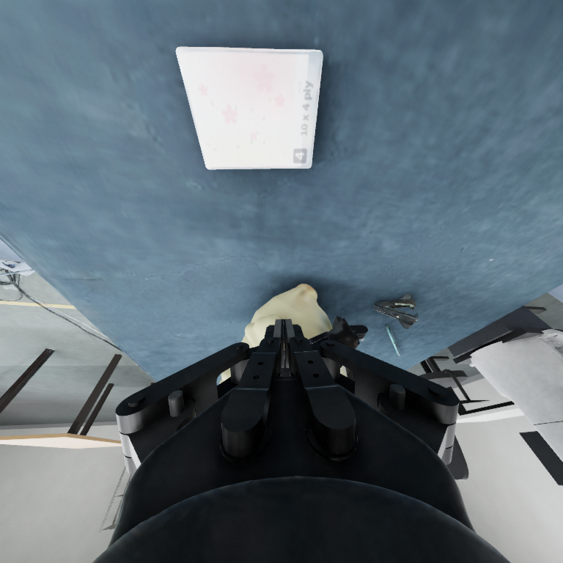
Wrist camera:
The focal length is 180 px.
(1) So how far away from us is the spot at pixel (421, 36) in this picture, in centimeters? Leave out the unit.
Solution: 10.1
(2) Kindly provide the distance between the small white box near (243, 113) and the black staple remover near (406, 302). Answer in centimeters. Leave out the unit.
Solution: 30.0
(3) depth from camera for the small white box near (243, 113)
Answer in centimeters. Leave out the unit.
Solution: 10.1
